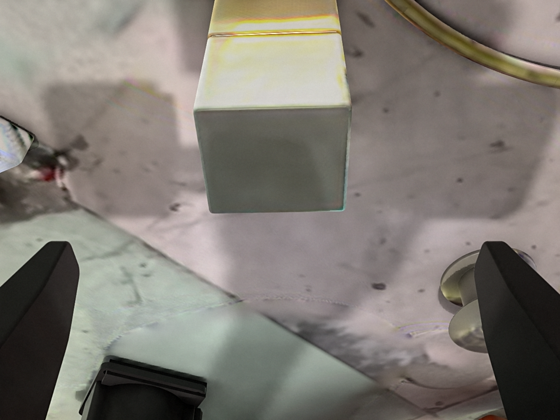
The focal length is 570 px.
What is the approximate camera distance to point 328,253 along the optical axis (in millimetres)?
274

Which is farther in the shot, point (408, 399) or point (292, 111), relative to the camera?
point (408, 399)

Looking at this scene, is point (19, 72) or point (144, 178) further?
point (144, 178)

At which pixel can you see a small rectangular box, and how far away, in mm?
(286,101), 131 mm

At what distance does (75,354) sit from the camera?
33.8 centimetres

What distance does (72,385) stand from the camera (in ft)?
1.190

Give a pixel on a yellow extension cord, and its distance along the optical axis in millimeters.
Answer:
(450, 42), 191 millimeters

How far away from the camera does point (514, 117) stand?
0.220m

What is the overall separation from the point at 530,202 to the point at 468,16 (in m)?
0.097

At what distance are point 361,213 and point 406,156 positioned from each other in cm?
3.6

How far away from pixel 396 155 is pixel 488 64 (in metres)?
0.053

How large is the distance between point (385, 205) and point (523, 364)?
152 millimetres

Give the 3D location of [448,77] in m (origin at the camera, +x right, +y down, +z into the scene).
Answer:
(0.061, -0.048, 0.208)

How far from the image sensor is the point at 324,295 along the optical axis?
0.297 m

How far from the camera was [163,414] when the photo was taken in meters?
0.332

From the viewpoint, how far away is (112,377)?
13.10 inches

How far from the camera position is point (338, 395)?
1.216 feet

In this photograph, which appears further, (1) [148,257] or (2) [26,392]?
(1) [148,257]

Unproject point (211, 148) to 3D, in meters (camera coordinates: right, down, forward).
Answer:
(-0.016, -0.015, 0.138)
